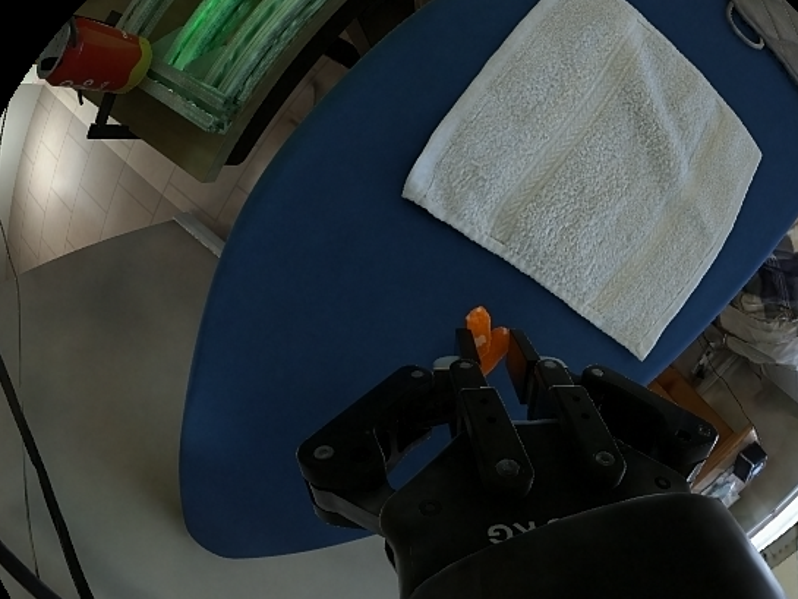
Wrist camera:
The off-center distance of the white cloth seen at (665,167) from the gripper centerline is 136 millimeters right.
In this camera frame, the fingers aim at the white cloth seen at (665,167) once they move up.
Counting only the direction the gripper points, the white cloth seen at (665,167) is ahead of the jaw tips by 58 millimeters.
